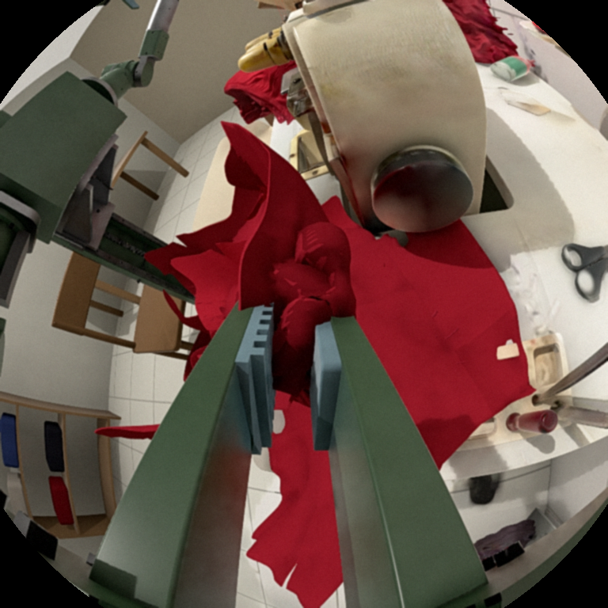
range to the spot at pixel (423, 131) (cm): 12.5
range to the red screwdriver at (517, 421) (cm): 11.0
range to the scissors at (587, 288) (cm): 11.2
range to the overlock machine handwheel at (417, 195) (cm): 15.1
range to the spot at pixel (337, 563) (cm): 7.8
